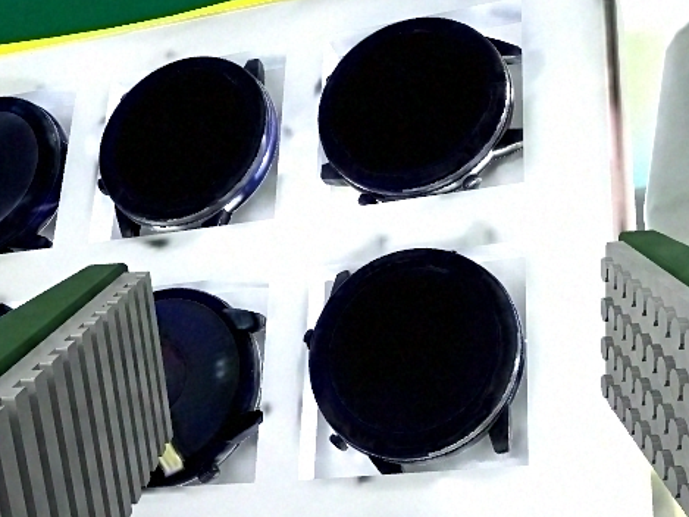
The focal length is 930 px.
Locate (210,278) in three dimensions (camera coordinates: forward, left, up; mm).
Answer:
(239, 33, -5)

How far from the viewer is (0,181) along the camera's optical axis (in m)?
0.274

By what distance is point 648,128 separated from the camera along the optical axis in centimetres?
26.8

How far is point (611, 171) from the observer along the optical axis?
209 mm

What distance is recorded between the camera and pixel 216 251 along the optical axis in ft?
0.791

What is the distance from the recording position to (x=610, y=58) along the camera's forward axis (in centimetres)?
22.0

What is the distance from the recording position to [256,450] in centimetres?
22.6

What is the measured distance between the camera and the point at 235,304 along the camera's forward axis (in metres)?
0.244

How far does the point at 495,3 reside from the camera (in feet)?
0.783

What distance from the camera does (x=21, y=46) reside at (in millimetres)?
378

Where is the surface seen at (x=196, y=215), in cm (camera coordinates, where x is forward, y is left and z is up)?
(24.6, 3.7, 1.1)
